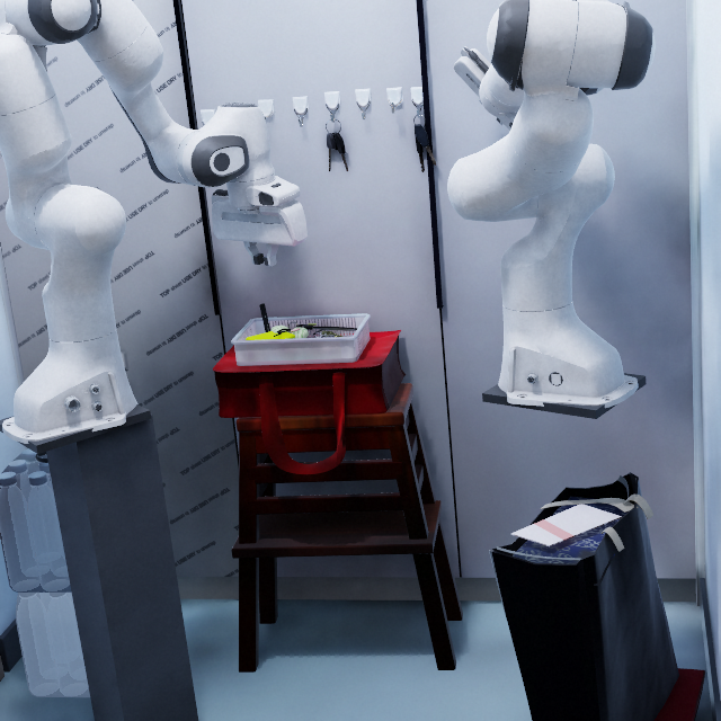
<question>the black bag at pixel x=620, y=662 further than 0.9 m from cam</question>
<answer>Yes.</answer>
<question>Depth estimate for the spot at pixel x=641, y=483, please.</question>
<answer>2.56 m.</answer>
<question>Tell me the distance from the viewpoint to the spot at pixel x=261, y=657.</question>
<answer>2.60 m.</answer>
<question>Find the depth of the white plastic basket at pixel x=309, y=345.</question>
<answer>2.40 m.</answer>
<question>How far is the white plastic basket at pixel x=309, y=345 to the spot at pixel x=641, y=483?</question>
<answer>0.71 m.</answer>
<question>Which of the spot at pixel x=374, y=451 and the spot at pixel x=134, y=122 is the camera farther from?</question>
<answer>The spot at pixel x=374, y=451.</answer>
<question>Give me the range from the camera to the keychain at pixel x=279, y=329.</question>
<answer>2.49 m.</answer>
